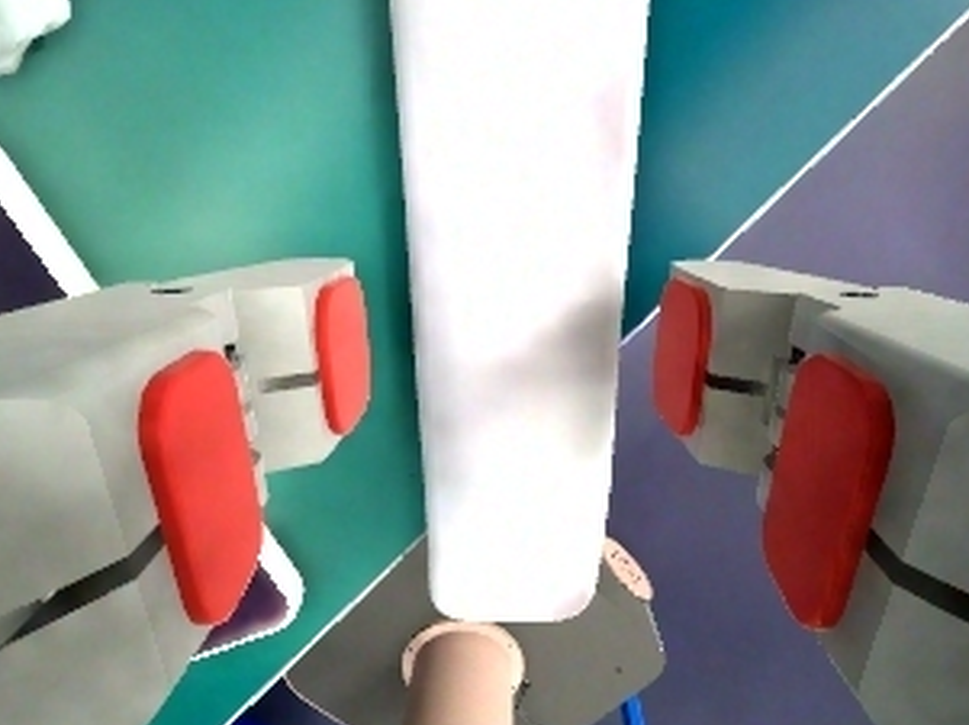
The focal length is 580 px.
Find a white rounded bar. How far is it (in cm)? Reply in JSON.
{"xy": [523, 330], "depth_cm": 15.3}
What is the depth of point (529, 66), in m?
0.13
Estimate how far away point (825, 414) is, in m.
0.07
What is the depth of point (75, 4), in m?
0.13
